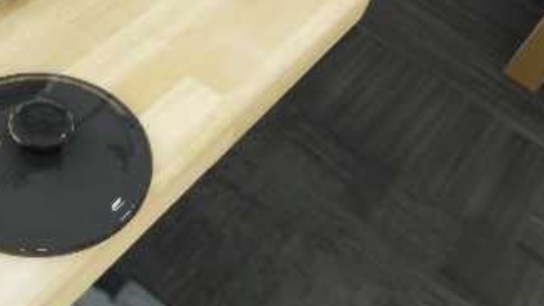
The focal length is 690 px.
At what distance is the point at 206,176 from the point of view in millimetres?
1321

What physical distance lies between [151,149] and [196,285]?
838mm

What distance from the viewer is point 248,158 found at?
54.24 inches

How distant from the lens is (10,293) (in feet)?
1.020

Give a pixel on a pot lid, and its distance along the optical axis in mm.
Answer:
(14, 147), 336 mm

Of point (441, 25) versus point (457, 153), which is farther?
point (441, 25)

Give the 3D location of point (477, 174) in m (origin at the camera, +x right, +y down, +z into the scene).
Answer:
(0.441, 0.048, 1.533)

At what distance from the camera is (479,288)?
4.440ft

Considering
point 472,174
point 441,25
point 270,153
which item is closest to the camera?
point 270,153

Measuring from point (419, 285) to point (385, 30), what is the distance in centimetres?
69.3

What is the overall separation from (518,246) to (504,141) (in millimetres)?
281

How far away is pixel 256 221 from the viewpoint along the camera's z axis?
4.245ft

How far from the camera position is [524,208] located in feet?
4.965

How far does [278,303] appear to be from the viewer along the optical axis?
1.206m

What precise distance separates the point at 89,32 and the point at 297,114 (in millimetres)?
1077

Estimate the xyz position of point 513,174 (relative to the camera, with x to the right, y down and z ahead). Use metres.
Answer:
(0.525, 0.048, 1.563)

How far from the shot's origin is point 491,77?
5.718ft

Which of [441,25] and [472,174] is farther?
[441,25]
